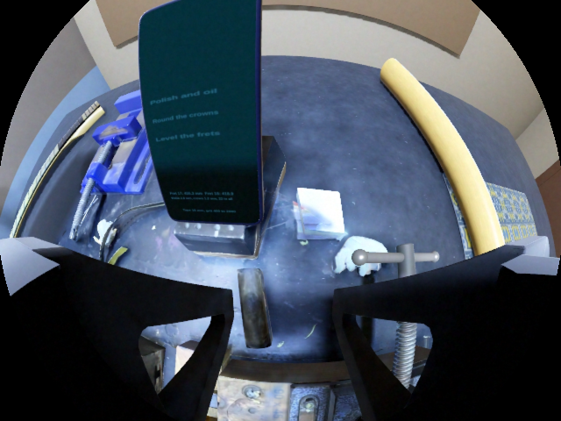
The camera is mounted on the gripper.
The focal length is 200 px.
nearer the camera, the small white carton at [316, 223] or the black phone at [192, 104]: black phone
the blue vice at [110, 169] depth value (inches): 7.7
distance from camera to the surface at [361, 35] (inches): 18.3
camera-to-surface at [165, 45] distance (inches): 2.6
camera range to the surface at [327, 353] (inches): 5.6
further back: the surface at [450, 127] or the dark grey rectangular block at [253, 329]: surface at [450, 127]
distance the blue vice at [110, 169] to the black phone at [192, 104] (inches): 8.5
